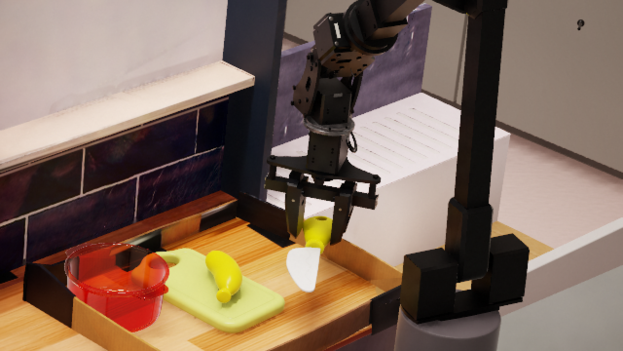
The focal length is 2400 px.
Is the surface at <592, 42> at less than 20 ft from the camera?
Yes.
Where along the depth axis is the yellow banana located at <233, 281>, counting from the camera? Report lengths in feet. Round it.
Roughly 7 ft from the viewpoint.
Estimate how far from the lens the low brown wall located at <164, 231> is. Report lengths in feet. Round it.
I'd say 7 ft.
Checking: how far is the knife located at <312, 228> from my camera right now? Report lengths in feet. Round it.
Its depth is about 7 ft.
